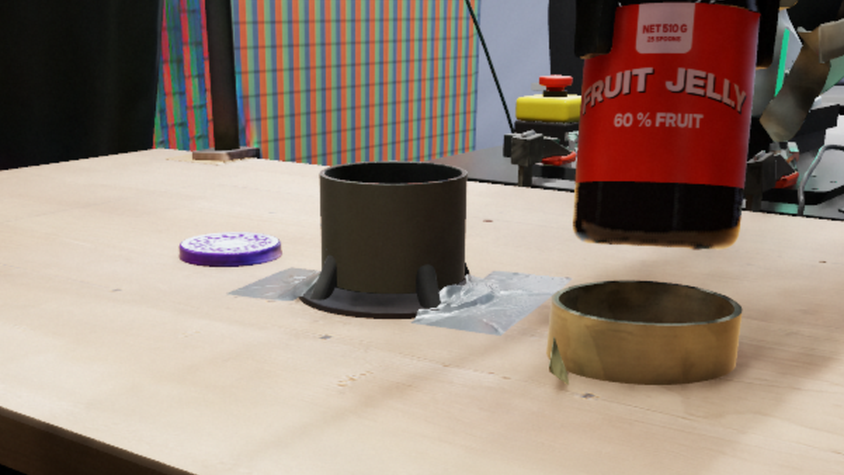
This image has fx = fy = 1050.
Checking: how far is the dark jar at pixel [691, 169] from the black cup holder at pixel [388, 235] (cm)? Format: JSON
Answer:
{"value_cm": 16.7}
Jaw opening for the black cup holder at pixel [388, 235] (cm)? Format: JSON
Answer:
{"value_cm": 7.6}
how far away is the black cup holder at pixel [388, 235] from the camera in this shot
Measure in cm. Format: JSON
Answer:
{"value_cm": 53.6}
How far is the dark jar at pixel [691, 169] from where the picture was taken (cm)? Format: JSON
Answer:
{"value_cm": 42.2}
